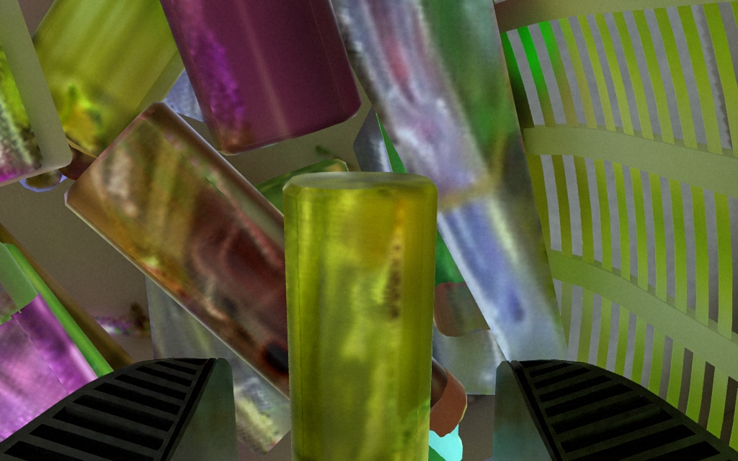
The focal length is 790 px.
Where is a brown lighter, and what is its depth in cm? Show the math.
Position in the image: (188, 236)
Edge pixels: (174, 299), (264, 196)
Size in pixels = √((264 − 174)² + (299 − 196)²) = 137 px
True size ≈ 2.2 cm
Depth = focal length × true size / size in pixels = 790 × 2.2 / 137 = 12.7 cm
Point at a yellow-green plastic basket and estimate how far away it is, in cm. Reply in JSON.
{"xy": [718, 340], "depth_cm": 11.7}
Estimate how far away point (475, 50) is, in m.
0.12
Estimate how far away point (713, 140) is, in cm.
10.6
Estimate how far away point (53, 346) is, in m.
0.13
